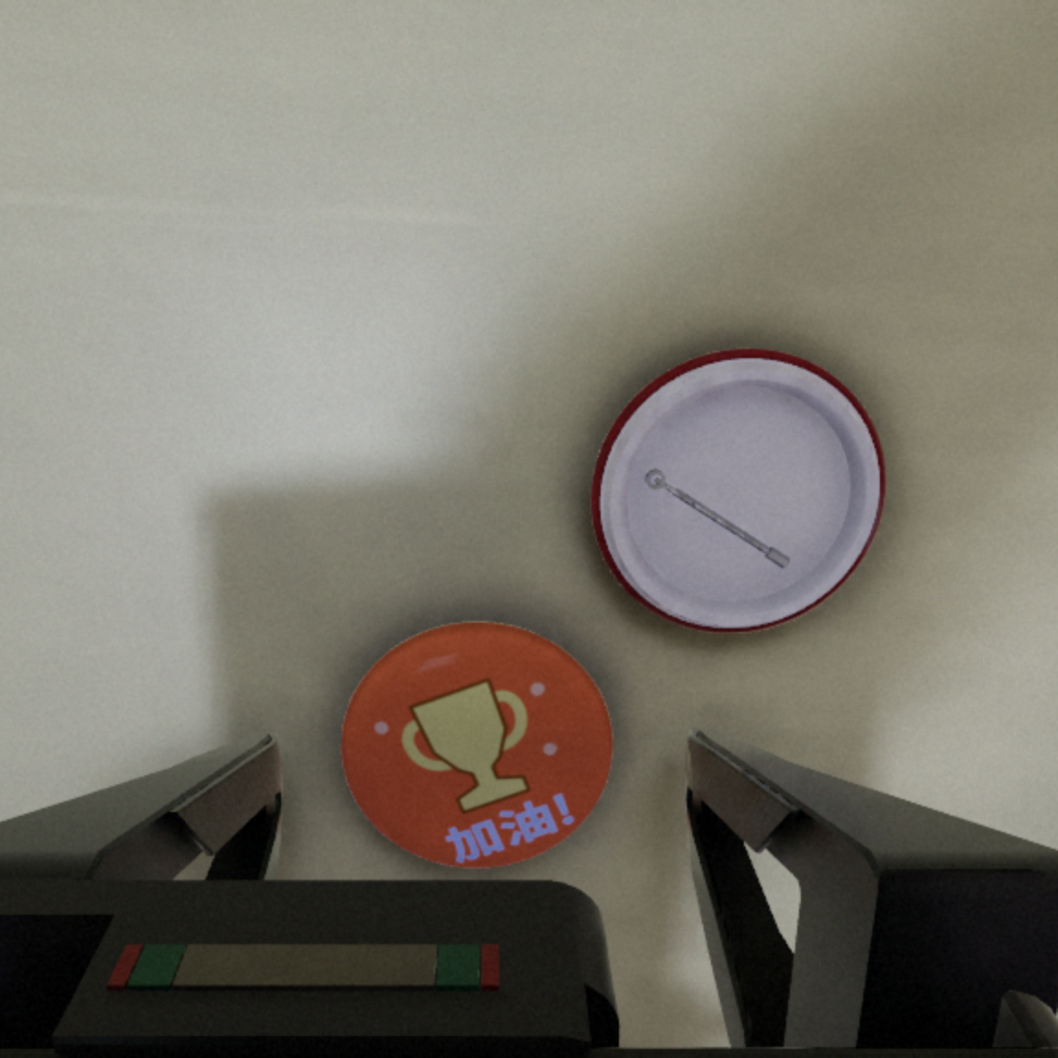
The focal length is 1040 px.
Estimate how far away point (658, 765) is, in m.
0.199
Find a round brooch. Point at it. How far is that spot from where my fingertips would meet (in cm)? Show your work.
Where the fingertips would meet: at (486, 774), depth ≈ 18.2 cm
Round brooch: at (792, 476), depth ≈ 17.7 cm
Forward = object depth − fingertip depth = 17.7 − 18.2 = -0.5 cm
Right of the fingertips ≈ 5.2 cm
Down from the fingertips ≈ -5.2 cm
Total distance = √(forward² + right² + down²) = √((-0.5)² + 5.2² + (-5.2)²) = 7.4 cm
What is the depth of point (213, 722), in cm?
19.5
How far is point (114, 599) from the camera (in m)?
0.187
